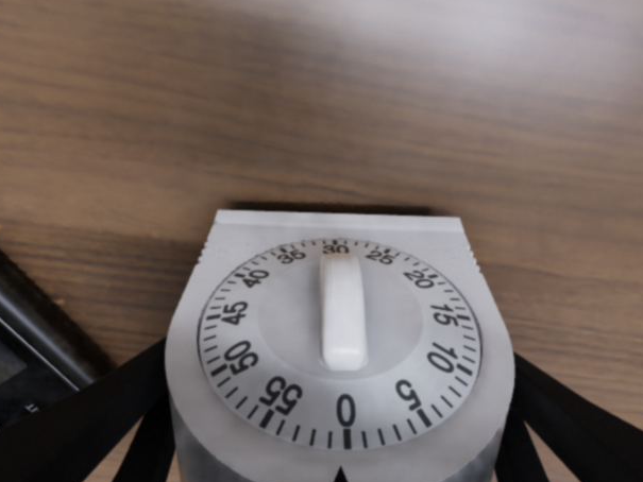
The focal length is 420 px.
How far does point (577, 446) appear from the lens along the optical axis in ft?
0.233

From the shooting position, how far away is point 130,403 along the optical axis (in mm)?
81

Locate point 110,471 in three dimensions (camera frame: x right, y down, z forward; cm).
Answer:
(-10.7, 11.7, 21.4)

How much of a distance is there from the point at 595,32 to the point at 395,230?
83 millimetres

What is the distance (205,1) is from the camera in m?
0.125

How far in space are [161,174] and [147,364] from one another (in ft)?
0.259

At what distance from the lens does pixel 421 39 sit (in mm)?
126

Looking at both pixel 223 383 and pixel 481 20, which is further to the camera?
pixel 481 20

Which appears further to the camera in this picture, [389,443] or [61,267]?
[61,267]

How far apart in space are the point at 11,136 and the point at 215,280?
0.320ft

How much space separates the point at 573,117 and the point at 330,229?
0.086 m

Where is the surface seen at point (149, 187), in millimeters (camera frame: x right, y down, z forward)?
(-61, -19, 149)

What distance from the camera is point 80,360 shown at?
0.556 ft

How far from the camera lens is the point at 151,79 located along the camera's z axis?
13.4 cm

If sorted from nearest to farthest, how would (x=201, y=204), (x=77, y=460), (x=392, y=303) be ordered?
(x=77, y=460), (x=392, y=303), (x=201, y=204)

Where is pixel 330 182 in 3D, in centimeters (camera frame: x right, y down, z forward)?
(0.3, -2.0, 14.6)

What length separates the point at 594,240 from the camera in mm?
151

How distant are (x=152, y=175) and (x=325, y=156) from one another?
6.1 cm

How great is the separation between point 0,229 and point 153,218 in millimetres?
59

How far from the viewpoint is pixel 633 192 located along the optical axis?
14.3cm

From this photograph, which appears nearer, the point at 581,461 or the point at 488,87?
the point at 581,461

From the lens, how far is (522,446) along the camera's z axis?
9.7 centimetres

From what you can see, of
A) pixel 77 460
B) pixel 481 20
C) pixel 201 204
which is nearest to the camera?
pixel 77 460
